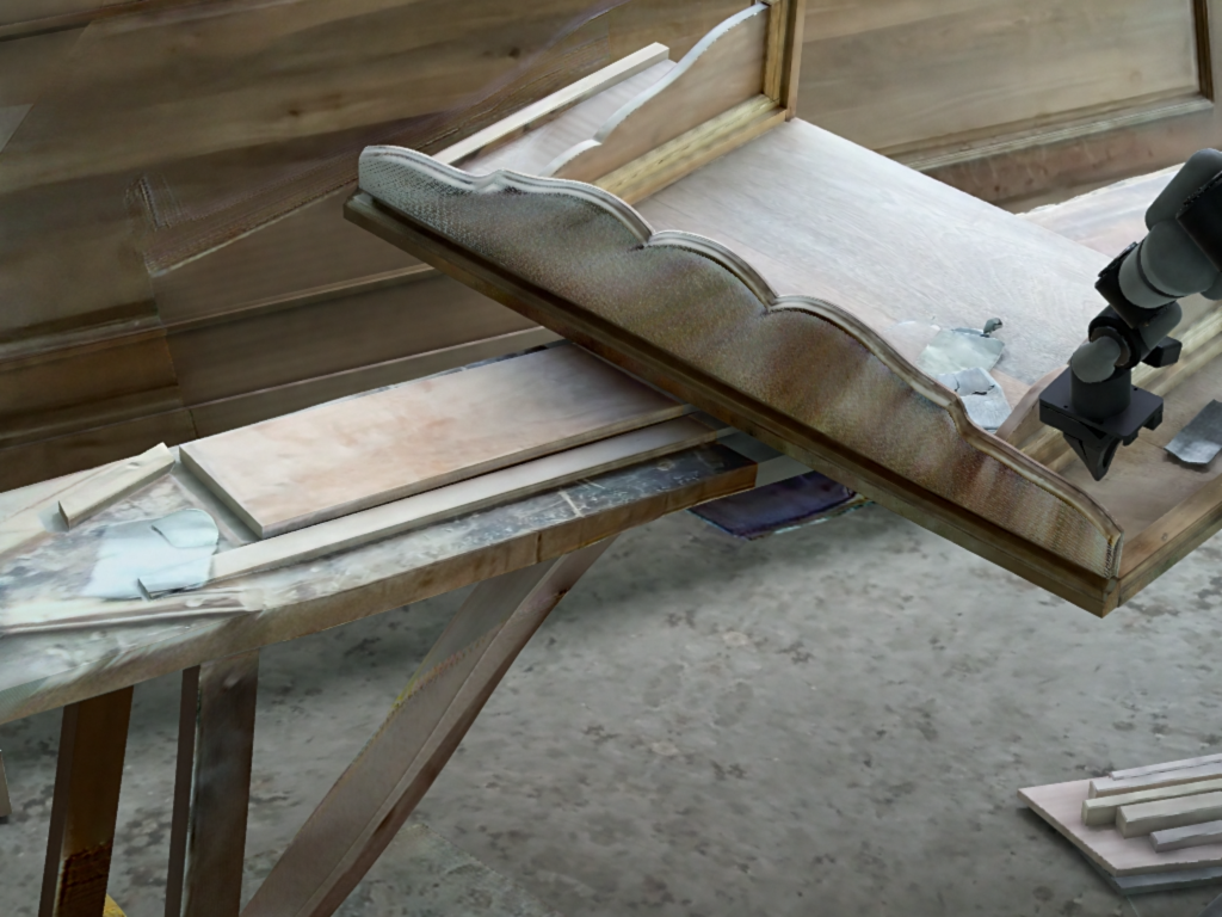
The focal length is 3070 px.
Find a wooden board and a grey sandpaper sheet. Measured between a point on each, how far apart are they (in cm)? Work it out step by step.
Wooden board: pixel (352, 465), depth ≈ 303.0 cm
Grey sandpaper sheet: pixel (1195, 448), depth ≈ 307.1 cm
Offset in the image plane ≈ 83.8 cm
Depth offset = 307.1 − 303.0 = 4.1 cm
Straight-line distance = √(offset in the image plane² + depth offset²) = √(83.8² + 4.1²) = 83.9 cm
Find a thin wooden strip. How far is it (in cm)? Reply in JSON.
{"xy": [1092, 814], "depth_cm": 376.7}
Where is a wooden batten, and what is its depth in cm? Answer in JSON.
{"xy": [267, 555], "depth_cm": 292.7}
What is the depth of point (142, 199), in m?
3.685
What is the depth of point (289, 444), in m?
3.054
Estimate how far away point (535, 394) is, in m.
3.137
